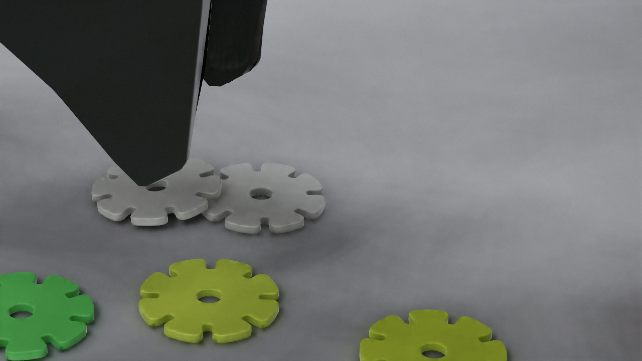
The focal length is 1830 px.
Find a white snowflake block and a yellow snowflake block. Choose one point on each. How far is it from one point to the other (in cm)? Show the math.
White snowflake block: at (240, 210), depth: about 44.8 cm
Yellow snowflake block: at (159, 308), depth: about 41.0 cm
Difference in the image plane: about 2.7 cm
Depth difference = 44.8 - 41.0 = 3.8 cm
Straight-line distance = sqrt(difference in the image plane^2 + depth difference^2) = sqrt(2.7^2 + 3.8^2) = 4.7 cm
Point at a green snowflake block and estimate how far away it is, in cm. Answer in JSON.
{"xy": [64, 303], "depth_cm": 41.0}
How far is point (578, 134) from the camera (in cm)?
49.4
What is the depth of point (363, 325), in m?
0.411
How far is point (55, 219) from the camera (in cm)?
44.6
